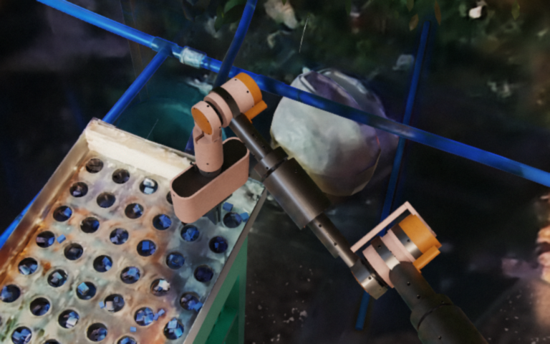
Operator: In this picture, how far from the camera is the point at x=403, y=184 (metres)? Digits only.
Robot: 2.49
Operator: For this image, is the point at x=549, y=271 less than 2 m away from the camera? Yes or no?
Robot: No.
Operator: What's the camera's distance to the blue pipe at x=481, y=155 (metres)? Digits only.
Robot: 1.64
